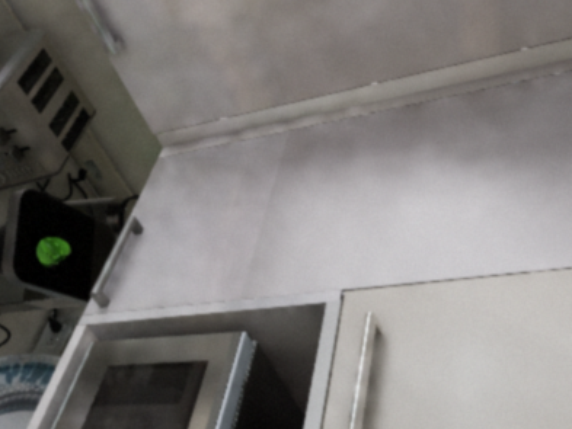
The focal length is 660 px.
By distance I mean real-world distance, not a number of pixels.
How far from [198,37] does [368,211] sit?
43.1 cm

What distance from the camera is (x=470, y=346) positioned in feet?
2.375

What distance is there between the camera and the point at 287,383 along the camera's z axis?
3.268 feet

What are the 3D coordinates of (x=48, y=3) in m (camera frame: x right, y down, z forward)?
(-0.535, -0.474, 1.506)

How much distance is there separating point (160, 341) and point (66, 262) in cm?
39.5

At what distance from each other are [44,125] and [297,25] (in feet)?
2.153

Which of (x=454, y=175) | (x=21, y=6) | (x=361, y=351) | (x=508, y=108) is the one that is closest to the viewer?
(x=361, y=351)

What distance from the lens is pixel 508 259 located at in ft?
2.618

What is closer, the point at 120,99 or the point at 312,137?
the point at 312,137

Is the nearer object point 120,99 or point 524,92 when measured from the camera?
point 524,92

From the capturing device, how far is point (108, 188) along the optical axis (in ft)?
6.079

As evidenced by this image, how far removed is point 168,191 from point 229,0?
33.7cm

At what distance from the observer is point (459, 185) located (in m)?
0.924

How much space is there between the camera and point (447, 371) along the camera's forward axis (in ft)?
2.331

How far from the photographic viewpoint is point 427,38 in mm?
1060

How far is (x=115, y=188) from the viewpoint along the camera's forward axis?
6.062 ft

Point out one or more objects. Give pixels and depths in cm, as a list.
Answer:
- silver toaster (42, 118): 143.5 cm
- cabinet door (462, 403): 67.6 cm

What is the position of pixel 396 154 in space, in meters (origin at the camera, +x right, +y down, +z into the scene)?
(0.166, -0.089, 1.023)
